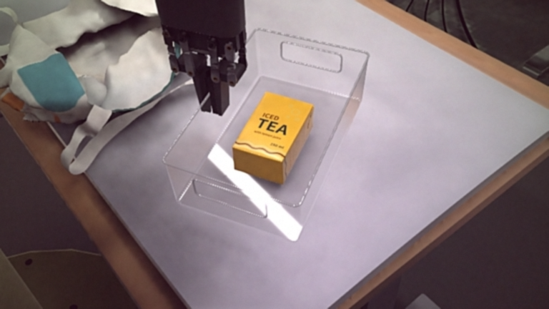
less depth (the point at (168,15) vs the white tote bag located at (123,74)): the point at (168,15)
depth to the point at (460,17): 1992 mm
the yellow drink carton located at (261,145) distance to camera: 629 mm
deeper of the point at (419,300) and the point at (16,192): the point at (16,192)
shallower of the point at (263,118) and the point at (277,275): the point at (277,275)
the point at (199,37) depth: 584 mm
